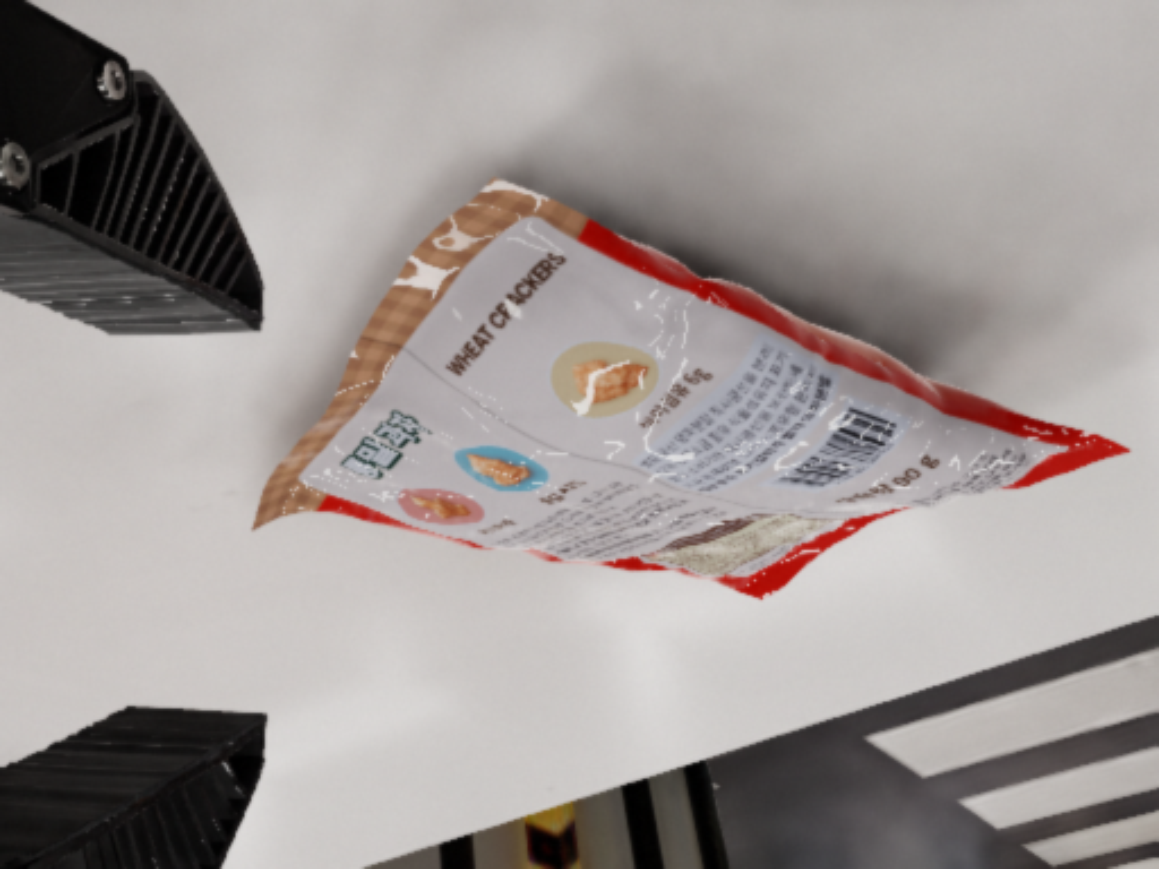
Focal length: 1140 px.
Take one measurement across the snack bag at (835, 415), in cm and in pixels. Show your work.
Real size ≈ 22.5 cm
Edges: (353, 351), (1125, 454)
Size in the image = √((1125 − 353)² + (454 − 351)²) = 779 px
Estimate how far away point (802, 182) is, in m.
0.290
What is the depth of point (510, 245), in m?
0.251
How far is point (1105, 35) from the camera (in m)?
0.264
